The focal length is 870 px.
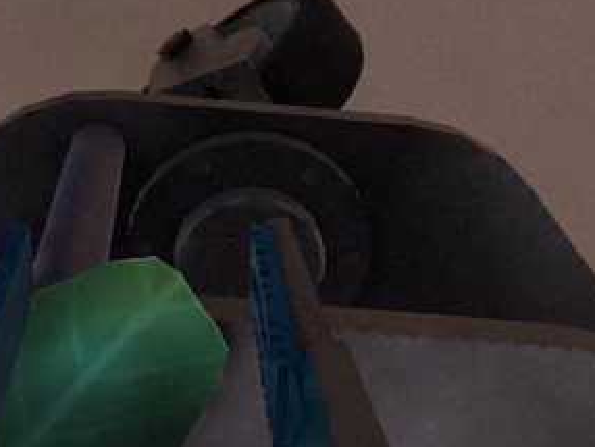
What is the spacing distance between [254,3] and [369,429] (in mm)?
441

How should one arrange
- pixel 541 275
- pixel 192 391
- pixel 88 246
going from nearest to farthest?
pixel 192 391 < pixel 88 246 < pixel 541 275

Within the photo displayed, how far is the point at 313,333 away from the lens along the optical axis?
5.45 inches

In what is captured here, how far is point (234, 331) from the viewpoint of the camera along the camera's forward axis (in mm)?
190

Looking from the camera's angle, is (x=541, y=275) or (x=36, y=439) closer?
(x=36, y=439)

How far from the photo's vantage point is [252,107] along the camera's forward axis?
1.054ft

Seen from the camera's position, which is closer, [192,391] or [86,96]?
[192,391]

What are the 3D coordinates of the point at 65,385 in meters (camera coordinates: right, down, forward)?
(-0.050, 0.035, 0.185)

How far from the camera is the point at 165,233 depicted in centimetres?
32.5

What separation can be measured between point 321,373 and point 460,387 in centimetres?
9.0

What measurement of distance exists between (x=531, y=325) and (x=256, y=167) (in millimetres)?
135

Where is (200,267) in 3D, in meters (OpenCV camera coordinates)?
(-0.036, 0.016, 0.322)

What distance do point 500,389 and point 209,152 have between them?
14.6 centimetres

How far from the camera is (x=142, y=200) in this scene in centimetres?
31.8

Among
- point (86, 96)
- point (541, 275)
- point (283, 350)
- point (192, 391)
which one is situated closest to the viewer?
point (283, 350)

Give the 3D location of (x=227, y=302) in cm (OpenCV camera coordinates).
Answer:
(-1.6, 1.8, 19.5)

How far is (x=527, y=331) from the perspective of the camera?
20.6 centimetres

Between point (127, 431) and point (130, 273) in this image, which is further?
point (127, 431)

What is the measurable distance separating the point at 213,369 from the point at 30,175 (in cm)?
16.0

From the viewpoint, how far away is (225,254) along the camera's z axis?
32.1 centimetres

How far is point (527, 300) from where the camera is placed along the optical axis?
0.368m

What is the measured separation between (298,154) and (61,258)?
0.393 ft

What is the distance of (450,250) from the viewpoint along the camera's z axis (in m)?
0.354
